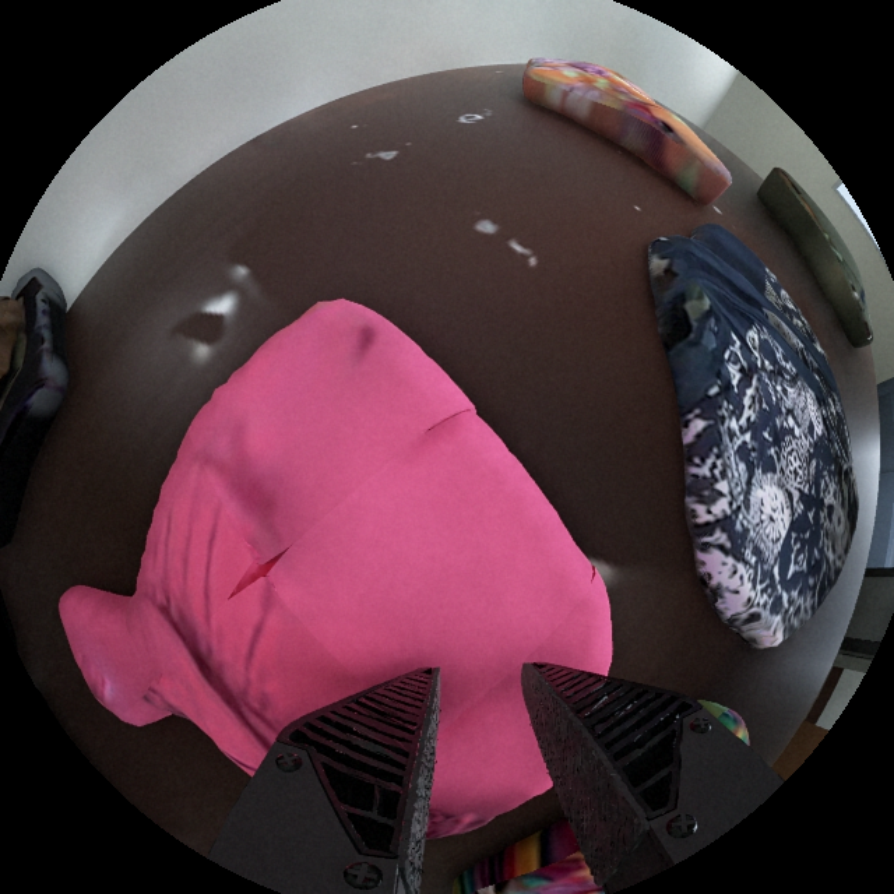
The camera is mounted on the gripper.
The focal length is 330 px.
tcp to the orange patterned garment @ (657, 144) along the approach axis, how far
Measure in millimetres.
The remaining forward travel before the fingers are even with the orange patterned garment @ (657, 144) is 47 millimetres.
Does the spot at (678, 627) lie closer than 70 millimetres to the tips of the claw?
no
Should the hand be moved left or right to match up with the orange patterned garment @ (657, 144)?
The orange patterned garment @ (657, 144) lies to the gripper's right.
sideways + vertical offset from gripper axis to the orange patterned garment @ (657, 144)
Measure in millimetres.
In the end effector's frame, pointing the fingers straight at the orange patterned garment @ (657, 144) calls for a shift of 183 millimetres to the right and 354 millimetres up.
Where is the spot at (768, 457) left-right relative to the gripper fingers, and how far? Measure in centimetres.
Laterally, the spot at (768, 457) lies away from the gripper tips by 15.9 centimetres to the right.
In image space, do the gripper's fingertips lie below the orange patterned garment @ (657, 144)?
Yes.
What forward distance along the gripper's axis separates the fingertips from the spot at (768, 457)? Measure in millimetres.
Depth-wise, along the approach, the spot at (768, 457) lies in front of the fingers by 24 millimetres.
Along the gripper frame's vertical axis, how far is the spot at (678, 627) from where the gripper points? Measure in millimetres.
The up/down move of the end effector in its own frame that lines it up with the spot at (678, 627) is 16 millimetres down.
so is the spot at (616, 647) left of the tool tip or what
no
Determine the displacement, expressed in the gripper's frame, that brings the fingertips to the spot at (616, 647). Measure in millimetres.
Measured from the fingertips in the gripper frame, the spot at (616, 647) lies 65 millimetres to the right, 17 millimetres down and 33 millimetres forward.
